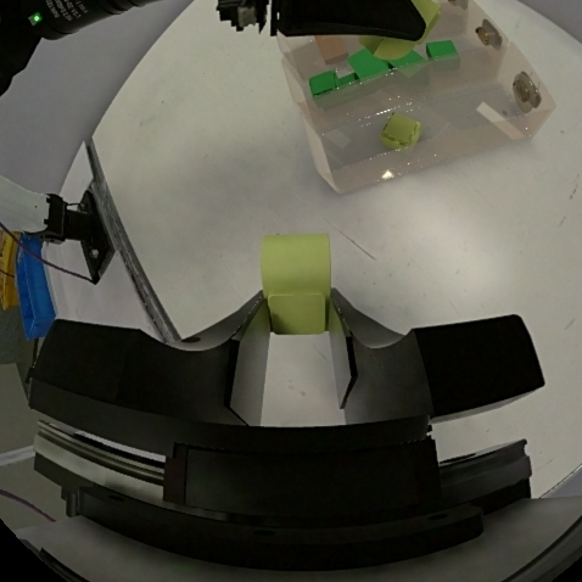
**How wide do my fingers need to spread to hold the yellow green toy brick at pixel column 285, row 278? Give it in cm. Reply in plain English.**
About 3.2 cm, judging by the image.

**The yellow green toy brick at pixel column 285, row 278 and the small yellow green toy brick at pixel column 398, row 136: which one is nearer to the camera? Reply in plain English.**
The yellow green toy brick is nearer the lens.

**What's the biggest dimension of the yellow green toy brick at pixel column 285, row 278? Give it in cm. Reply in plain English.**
That's around 5.0 cm.

